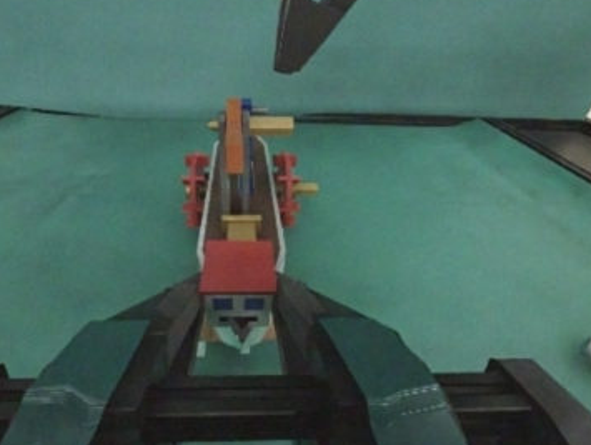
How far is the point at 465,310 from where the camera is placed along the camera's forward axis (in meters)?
0.239

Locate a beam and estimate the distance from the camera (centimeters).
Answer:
(232, 157), 12.2 centimeters

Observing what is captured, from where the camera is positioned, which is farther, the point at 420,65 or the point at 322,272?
the point at 420,65

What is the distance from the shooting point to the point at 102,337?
6.7cm

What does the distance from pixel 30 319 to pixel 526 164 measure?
21.90 inches

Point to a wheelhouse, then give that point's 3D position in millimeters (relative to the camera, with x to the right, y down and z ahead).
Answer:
[233, 262], at (-31, 18, 134)

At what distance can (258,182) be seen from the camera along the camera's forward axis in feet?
0.802

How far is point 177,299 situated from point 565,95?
67.3 cm

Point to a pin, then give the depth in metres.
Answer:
(258, 122), 0.166 metres

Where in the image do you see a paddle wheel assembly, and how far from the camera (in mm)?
(287, 185), 229 mm

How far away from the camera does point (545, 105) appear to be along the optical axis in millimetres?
535

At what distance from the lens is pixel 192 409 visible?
0.220 feet

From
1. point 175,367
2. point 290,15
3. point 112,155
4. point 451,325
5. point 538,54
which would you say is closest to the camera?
point 175,367

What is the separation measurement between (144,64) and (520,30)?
1.854ft

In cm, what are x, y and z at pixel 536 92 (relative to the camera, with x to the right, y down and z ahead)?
(37.3, -21.2, 52.2)

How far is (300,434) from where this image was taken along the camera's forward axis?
0.074 m

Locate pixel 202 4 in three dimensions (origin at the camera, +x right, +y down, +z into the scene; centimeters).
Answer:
(-13.8, -31.6, 37.9)

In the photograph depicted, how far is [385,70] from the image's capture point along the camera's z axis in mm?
472

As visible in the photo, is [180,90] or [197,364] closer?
[197,364]

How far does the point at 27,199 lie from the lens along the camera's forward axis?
26.6cm

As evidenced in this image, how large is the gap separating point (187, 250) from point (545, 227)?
1.143 ft
